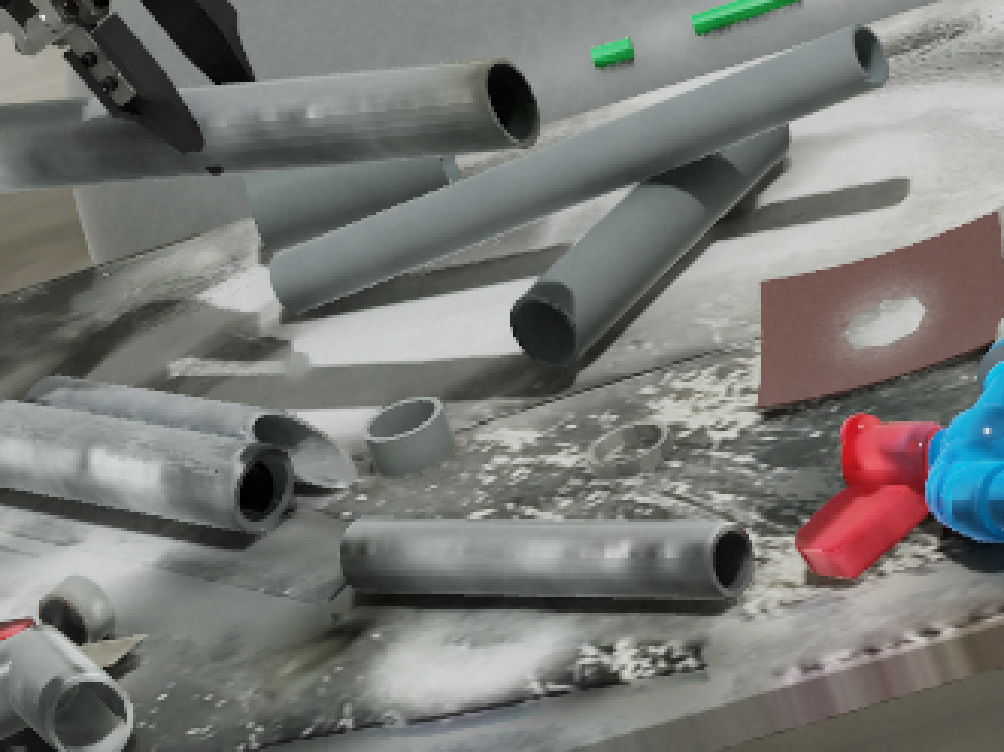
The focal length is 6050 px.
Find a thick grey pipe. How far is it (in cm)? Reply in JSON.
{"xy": [286, 128], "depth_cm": 188.0}
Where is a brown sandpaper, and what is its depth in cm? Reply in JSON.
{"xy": [796, 371], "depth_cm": 184.1}
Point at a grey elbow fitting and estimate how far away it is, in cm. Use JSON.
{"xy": [47, 671], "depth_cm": 177.9}
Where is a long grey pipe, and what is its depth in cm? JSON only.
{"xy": [574, 180], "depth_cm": 195.7}
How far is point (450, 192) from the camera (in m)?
1.985
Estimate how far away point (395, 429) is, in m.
1.899
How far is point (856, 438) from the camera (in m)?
1.728
